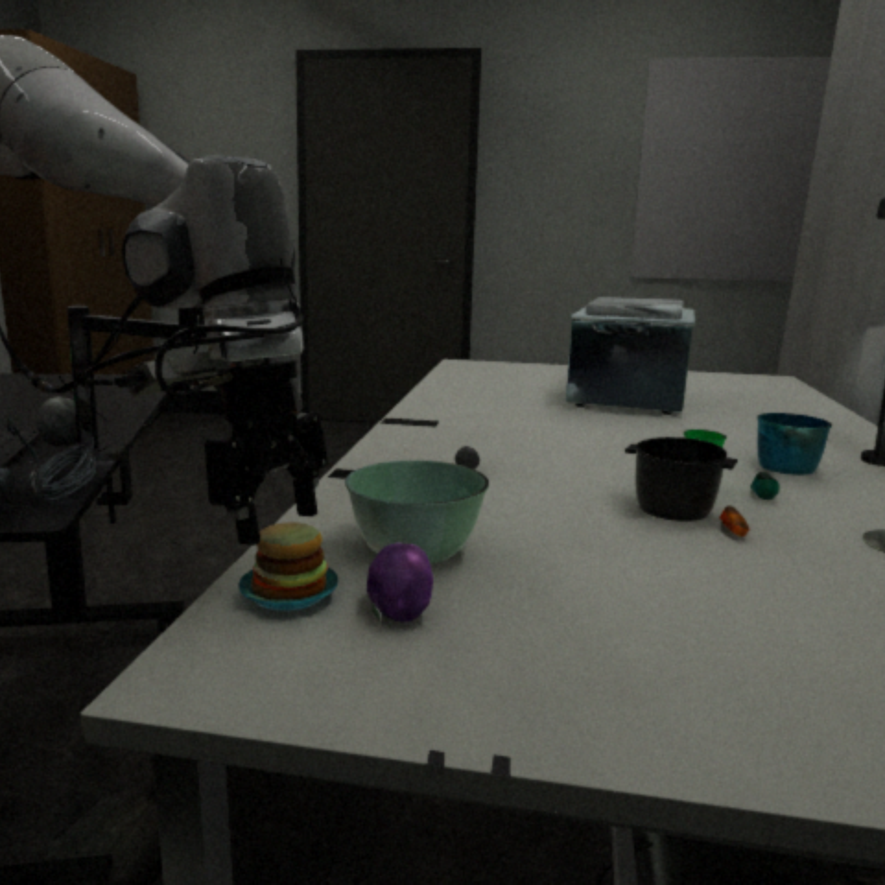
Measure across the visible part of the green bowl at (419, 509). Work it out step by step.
Physical size ≈ 14.2 cm
Edge pixels: (350, 494), (477, 520)
Size in pixels = √((477 − 350)² + (520 − 494)²) = 130 px
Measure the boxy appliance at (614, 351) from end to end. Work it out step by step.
Physical size ≈ 23.9 cm
Edge pixels: (569, 348), (689, 358)
Size in pixels = √((689 − 569)² + (358 − 348)²) = 120 px
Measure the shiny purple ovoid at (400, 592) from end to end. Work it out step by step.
Physical size ≈ 7.3 cm
Edge pixels: (400, 542), (400, 621)
Size in pixels = 621 − 542 = 79 px
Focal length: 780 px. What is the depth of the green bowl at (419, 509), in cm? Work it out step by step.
Distance = focal length × physical size ÷ size in pixels = 780 × 14.2 ÷ 130 = 85.2 cm
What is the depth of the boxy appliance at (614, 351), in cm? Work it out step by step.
Distance = focal length × physical size ÷ size in pixels = 780 × 23.9 ÷ 120 = 155.3 cm
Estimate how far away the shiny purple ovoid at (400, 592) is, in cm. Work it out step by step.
Distance = focal length × physical size ÷ size in pixels = 780 × 7.3 ÷ 79 = 72.1 cm
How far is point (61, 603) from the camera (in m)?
2.140
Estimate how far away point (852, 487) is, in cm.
116.8
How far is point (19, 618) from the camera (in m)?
2.171
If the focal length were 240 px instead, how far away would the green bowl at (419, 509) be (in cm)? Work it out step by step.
Distance = focal length × physical size ÷ size in pixels = 240 × 14.2 ÷ 130 = 26.2 cm
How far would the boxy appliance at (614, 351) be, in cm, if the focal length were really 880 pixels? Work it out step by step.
Distance = focal length × physical size ÷ size in pixels = 880 × 23.9 ÷ 120 = 175.3 cm
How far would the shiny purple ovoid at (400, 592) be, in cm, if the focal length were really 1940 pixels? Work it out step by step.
Distance = focal length × physical size ÷ size in pixels = 1940 × 7.3 ÷ 79 = 179.3 cm
